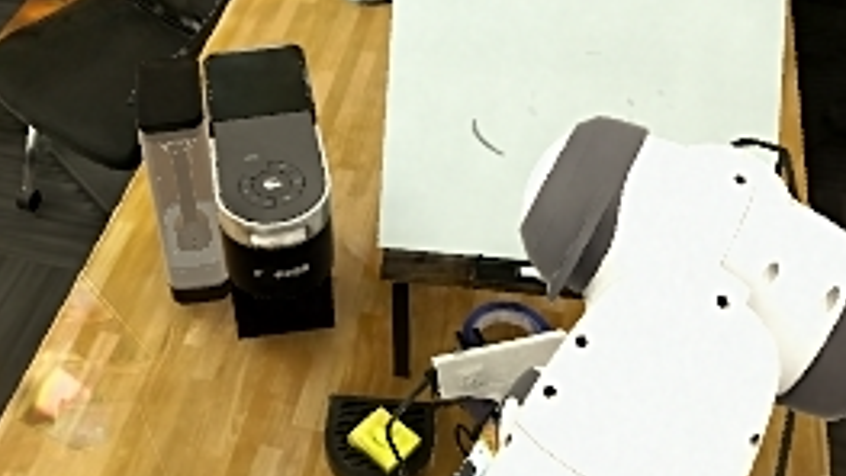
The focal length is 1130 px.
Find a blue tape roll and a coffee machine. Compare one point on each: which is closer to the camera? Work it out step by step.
Blue tape roll: at (487, 316), depth ~ 131.1 cm
Coffee machine: at (284, 236), depth ~ 112.7 cm
Compare the depths: 112.7 < 131.1
Closer: coffee machine
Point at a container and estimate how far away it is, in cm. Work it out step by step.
Pixel: (175, 78)
Opposite edges: (135, 97), (202, 91)
Apparent size = sqrt((202 - 135)**2 + (97 - 91)**2) = 67 px
Actual size ~ 7.7 cm
Distance from the camera = focal length * actual size / apparent size = 1130 * 7.7 / 67 = 129.9 cm
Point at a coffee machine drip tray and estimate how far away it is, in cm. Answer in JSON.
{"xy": [355, 461], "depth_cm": 122.4}
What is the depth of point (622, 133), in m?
0.65
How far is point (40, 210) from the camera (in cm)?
266.2
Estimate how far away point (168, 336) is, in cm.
141.4
